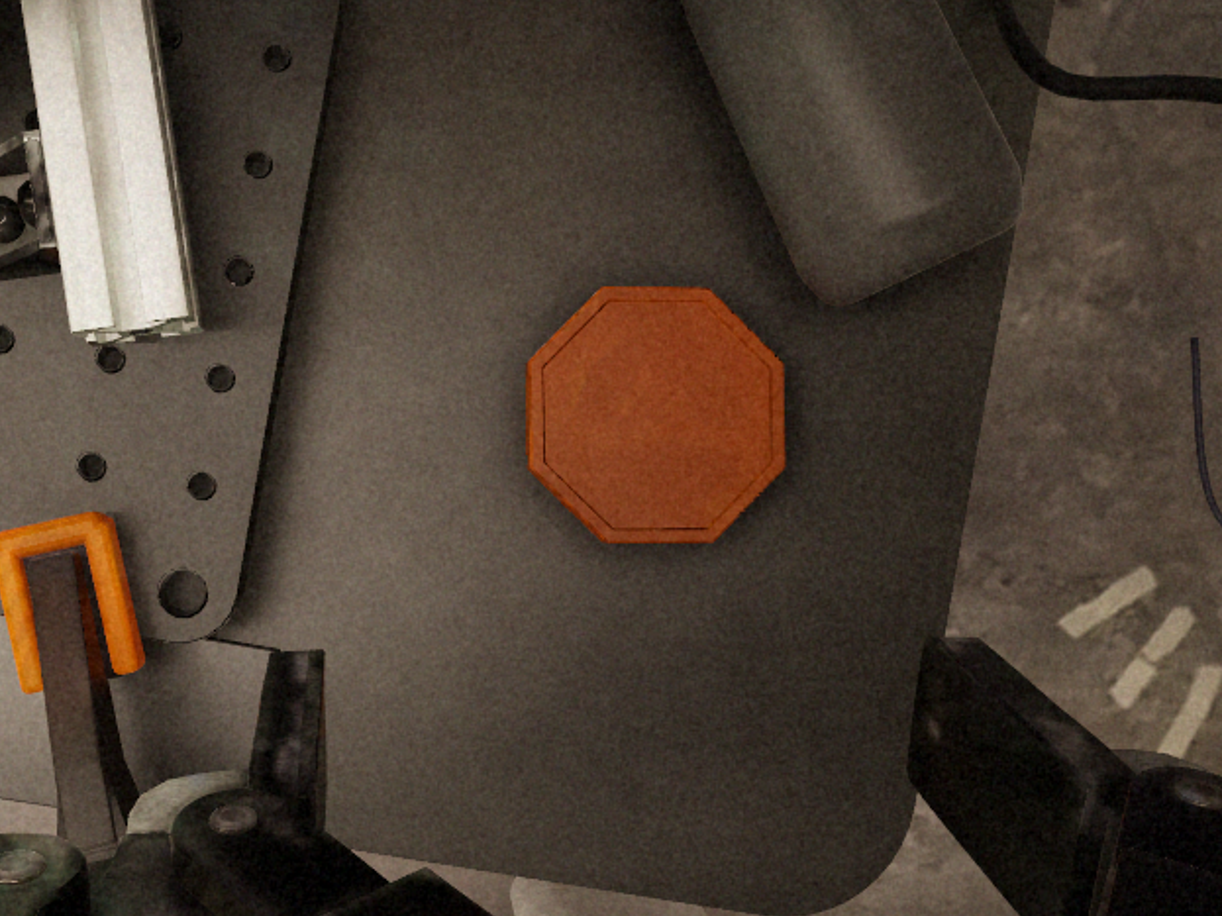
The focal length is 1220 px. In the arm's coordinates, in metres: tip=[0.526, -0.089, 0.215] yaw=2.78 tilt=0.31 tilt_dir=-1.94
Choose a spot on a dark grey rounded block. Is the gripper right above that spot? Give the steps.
Dark grey rounded block: pixel (873, 177)
Where the gripper would land: (495, 605)
Gap right in the image ≈ 0.077 m
Gap up in the image ≈ 0.094 m
Image right, in the arm's axes = (cos(yaw), sin(yaw)) = (cos(2.78), sin(2.78)) = (-0.935, 0.354)
Image up, in the arm's axes = (-sin(yaw), cos(yaw)) = (-0.354, -0.935)
Move = gap right * image right + gap up * image up = 0.077 * (-0.935, 0.354) + 0.094 * (-0.354, -0.935) = (-0.105, -0.061) m
New position = tip + move = (0.526, -0.089) + (-0.105, -0.061) = (0.421, -0.150) m
Distance to move = sqrt((-0.105)^2 + (-0.061)^2) = 0.121 m
Lined up (within 0.02 m)? 0.121 >= 0.02, so no
